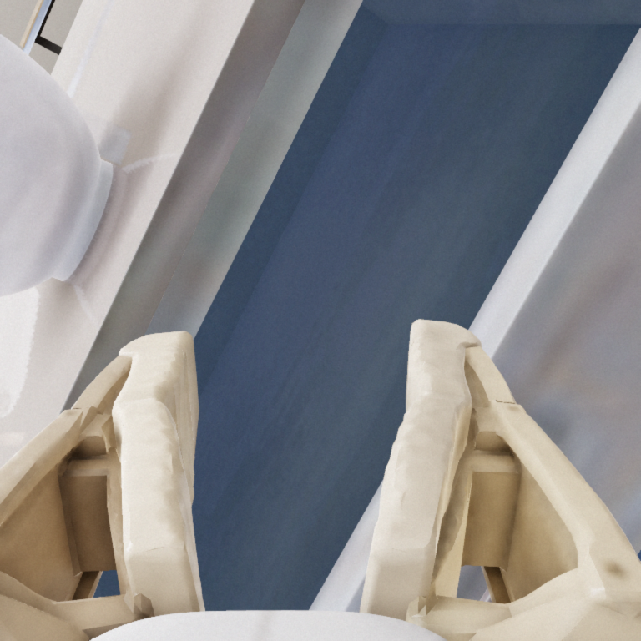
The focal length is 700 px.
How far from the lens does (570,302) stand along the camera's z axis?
10.24 inches

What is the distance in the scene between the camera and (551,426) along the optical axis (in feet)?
0.920

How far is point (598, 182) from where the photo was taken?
0.803 ft

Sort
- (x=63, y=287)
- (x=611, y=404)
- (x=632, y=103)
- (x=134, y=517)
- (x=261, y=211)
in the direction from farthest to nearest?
(x=261, y=211), (x=63, y=287), (x=611, y=404), (x=632, y=103), (x=134, y=517)

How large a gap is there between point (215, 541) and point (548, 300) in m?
0.443

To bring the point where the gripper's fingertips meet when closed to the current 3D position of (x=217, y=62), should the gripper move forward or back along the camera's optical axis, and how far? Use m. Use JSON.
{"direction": "forward", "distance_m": 0.077}

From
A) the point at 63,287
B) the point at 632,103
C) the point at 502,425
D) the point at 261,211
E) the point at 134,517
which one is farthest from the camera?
the point at 261,211

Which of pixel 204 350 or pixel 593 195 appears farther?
pixel 204 350

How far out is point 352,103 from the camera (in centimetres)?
68.0

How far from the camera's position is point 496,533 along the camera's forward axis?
0.122m

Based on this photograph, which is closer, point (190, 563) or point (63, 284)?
point (190, 563)

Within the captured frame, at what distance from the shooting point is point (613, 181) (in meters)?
0.247

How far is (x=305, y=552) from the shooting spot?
50.1 centimetres

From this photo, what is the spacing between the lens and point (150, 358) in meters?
0.141

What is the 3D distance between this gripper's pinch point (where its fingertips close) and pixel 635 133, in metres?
0.157

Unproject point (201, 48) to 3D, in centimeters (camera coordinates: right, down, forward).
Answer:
(-4.6, -10.5, 27.0)

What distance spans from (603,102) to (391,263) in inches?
11.32

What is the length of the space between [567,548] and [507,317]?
0.165m

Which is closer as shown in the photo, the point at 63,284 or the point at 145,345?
the point at 145,345

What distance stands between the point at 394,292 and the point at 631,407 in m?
0.243

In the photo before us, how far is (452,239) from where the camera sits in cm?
48.4

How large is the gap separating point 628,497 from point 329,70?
1.610ft

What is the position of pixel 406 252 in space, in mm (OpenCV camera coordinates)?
(64, -51, 524)

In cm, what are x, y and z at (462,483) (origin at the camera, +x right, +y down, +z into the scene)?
(2.2, 2.6, 11.1)

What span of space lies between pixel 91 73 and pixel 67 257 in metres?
0.252

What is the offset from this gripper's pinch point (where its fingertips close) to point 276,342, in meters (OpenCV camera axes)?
(-0.035, 0.008, 0.474)

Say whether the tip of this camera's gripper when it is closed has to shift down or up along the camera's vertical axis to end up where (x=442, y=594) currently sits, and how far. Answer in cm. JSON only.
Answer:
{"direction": "down", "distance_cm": 2.6}
